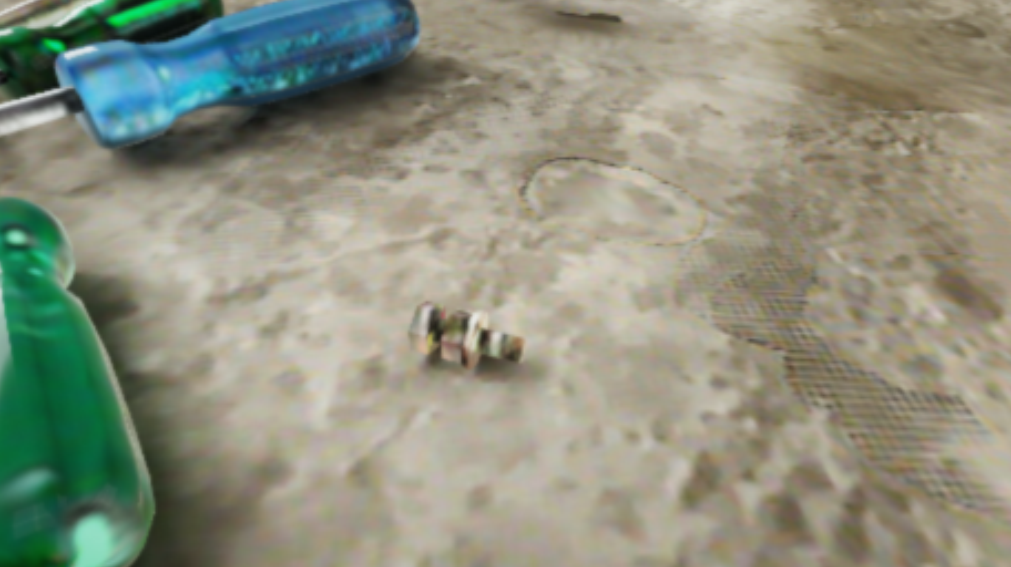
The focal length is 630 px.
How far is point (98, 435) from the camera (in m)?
0.103
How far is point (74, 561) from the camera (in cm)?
9.5
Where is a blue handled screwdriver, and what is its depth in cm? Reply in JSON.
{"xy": [340, 40], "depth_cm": 23.3}
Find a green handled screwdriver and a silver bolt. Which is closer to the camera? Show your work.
Green handled screwdriver: pixel (14, 324), depth ≈ 11.5 cm
Silver bolt: pixel (468, 331), depth ≈ 14.1 cm
Depths: 11.5 < 14.1
Closer to the camera: green handled screwdriver
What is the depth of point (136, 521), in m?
0.101
